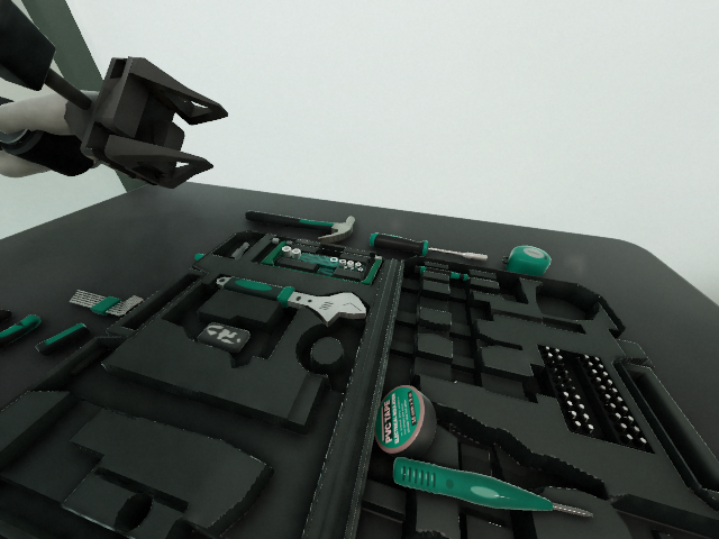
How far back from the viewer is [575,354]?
0.857 ft

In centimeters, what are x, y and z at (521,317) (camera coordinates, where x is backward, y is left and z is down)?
(-30.0, -19.7, 5.8)

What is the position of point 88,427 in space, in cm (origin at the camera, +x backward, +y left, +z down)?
(-18.8, 20.7, 12.0)

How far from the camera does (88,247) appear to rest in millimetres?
423

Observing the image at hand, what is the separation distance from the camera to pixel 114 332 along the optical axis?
25.7cm

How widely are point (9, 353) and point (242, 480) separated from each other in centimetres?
31.7

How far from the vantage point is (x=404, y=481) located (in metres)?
0.164

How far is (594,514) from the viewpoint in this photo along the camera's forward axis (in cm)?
16.1

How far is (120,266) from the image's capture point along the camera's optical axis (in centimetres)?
38.7

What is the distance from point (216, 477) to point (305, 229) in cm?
40.1

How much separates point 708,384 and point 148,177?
639 millimetres

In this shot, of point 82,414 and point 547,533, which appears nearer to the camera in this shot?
point 547,533

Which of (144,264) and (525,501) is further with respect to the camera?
(144,264)

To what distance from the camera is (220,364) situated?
0.764ft

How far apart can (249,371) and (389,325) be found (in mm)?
144

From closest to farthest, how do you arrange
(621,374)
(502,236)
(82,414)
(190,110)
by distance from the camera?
(82,414) < (621,374) < (190,110) < (502,236)

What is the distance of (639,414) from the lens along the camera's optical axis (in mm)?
212
